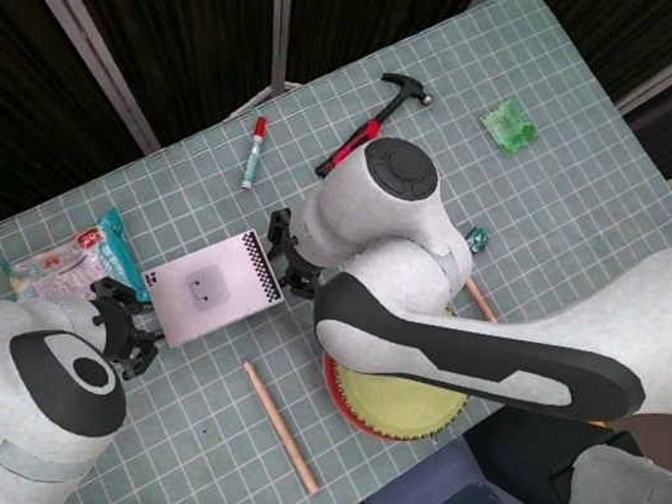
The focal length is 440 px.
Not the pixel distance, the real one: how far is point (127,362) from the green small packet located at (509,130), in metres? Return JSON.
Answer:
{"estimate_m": 0.794}
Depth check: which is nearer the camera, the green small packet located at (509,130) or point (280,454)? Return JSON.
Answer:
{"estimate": "point (280,454)"}
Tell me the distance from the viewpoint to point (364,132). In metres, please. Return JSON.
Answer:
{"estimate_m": 0.830}
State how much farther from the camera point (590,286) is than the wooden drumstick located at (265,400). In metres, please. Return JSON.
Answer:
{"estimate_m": 0.145}
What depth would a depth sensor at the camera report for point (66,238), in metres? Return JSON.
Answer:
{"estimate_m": 0.734}
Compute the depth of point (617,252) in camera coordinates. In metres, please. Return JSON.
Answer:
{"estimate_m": 0.887}
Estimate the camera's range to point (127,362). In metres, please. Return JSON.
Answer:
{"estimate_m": 0.534}
